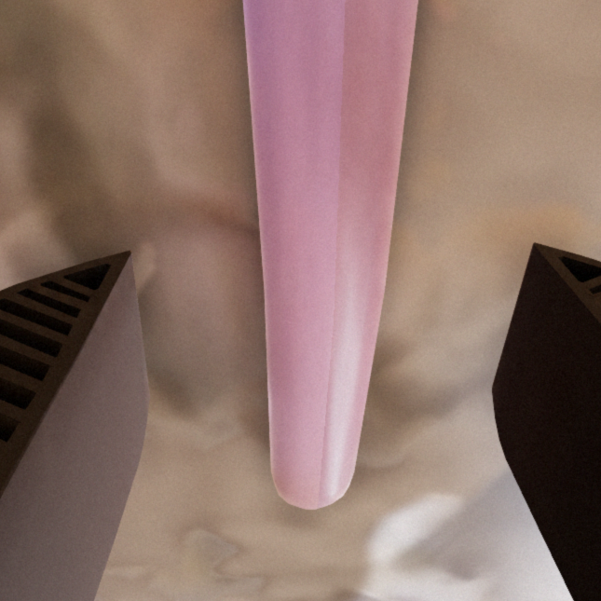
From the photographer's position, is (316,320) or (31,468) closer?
(31,468)

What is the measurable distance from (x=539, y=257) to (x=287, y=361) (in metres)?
0.04

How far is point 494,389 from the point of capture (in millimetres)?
80

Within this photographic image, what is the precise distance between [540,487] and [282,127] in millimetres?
49

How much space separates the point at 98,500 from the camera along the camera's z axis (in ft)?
0.20

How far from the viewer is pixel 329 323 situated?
7.7cm

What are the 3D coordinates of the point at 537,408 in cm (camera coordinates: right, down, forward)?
(2.7, 1.2, 6.9)

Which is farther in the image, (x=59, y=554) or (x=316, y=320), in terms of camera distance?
(x=316, y=320)

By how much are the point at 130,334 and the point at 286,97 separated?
3.2 centimetres

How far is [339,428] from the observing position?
0.09 m

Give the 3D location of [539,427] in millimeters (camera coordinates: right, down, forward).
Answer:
(27, 14, 68)

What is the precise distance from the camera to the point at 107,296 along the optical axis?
0.197ft

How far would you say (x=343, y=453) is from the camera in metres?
0.10

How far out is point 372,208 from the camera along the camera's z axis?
6.9 centimetres

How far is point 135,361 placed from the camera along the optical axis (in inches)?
2.83

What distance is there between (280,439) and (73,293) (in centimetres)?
4.5

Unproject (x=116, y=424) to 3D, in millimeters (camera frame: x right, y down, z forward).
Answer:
(-20, 14, 66)

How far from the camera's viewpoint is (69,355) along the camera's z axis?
0.172 feet

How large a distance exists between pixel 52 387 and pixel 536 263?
0.172 ft
